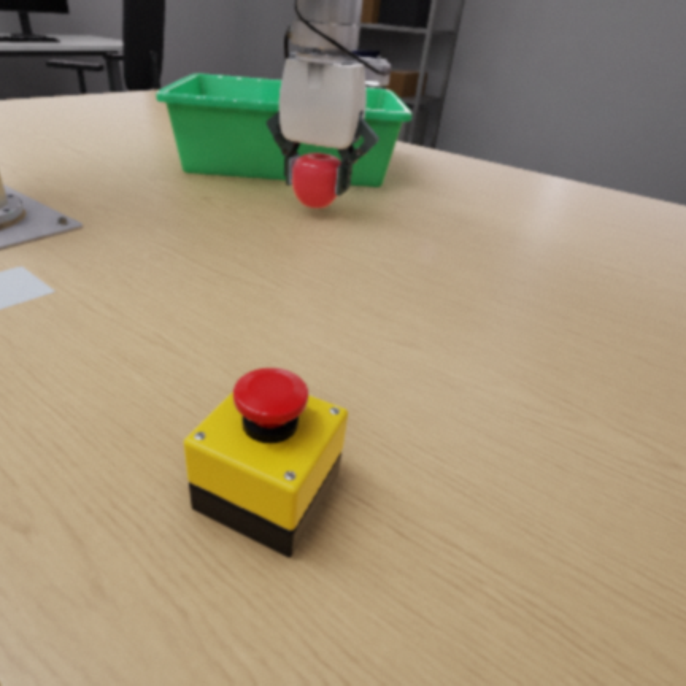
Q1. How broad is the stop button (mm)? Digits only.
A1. 85

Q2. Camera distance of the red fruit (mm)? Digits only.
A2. 653

